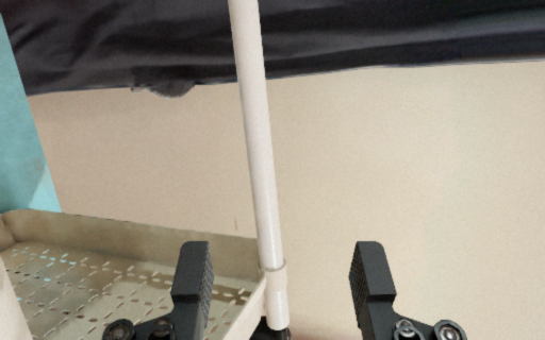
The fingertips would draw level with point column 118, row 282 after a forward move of fourteen centimetres.
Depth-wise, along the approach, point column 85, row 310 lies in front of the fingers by eleven centimetres.
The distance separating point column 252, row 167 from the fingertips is sixteen centimetres.
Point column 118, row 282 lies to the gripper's left.
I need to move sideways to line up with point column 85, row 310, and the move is seventeen centimetres to the left.
